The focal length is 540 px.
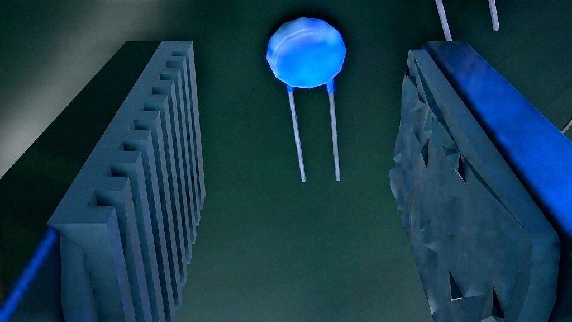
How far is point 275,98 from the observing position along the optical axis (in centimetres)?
9.9

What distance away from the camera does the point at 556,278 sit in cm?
3.7

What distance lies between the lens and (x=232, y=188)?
4.60 inches

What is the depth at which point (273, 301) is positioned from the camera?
150 mm

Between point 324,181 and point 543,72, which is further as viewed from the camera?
point 324,181

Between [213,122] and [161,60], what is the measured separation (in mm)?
39

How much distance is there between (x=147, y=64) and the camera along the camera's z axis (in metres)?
0.06

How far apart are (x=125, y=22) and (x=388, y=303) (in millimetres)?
103

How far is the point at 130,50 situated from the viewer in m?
0.07

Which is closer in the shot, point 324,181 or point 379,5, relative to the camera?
point 379,5

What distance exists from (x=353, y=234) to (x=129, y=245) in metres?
0.09

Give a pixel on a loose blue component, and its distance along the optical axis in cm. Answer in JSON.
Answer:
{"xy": [290, 60], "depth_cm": 8.7}

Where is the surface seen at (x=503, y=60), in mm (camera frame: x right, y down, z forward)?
(37, -17, 93)

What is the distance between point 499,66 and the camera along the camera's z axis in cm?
9.4

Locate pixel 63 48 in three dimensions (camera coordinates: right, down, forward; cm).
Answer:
(-3.8, -1.9, 9.2)

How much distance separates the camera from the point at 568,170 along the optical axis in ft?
0.14

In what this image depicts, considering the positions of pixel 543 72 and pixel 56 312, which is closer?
pixel 56 312
